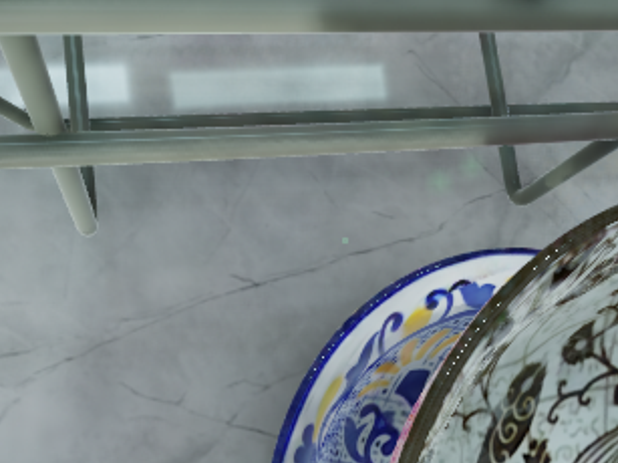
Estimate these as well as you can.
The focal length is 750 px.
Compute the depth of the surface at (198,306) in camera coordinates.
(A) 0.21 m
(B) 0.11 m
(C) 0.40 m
(A) 0.21 m
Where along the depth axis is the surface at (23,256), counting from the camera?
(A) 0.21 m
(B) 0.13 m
(A) 0.21 m
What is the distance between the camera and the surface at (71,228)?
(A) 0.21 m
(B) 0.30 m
(A) 0.21 m
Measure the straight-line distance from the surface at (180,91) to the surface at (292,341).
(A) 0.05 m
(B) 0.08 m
(B) 0.08 m
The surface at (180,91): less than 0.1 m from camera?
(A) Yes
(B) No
(B) No
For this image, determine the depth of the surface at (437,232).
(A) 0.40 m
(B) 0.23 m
(B) 0.23 m
